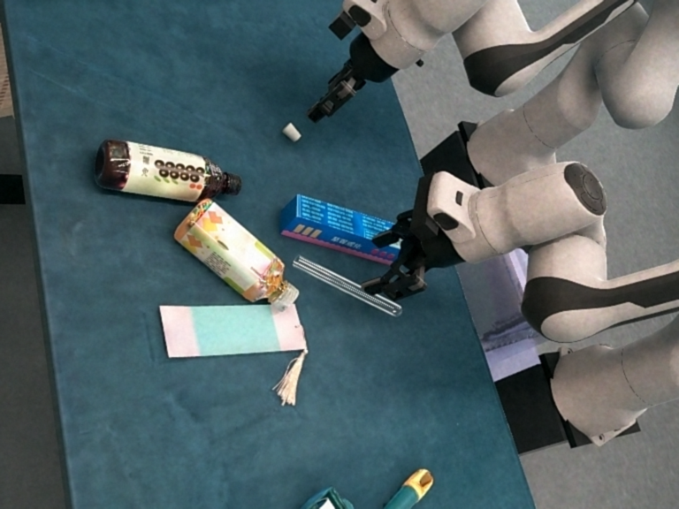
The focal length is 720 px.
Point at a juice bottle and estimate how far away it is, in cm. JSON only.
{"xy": [223, 244], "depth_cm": 94.9}
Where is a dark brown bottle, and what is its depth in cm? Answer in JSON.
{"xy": [151, 171], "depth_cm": 93.2}
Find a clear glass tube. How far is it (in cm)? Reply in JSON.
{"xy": [332, 281], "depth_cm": 108.3}
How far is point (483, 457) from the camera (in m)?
1.124
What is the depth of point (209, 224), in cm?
95.0
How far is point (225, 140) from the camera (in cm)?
110.4
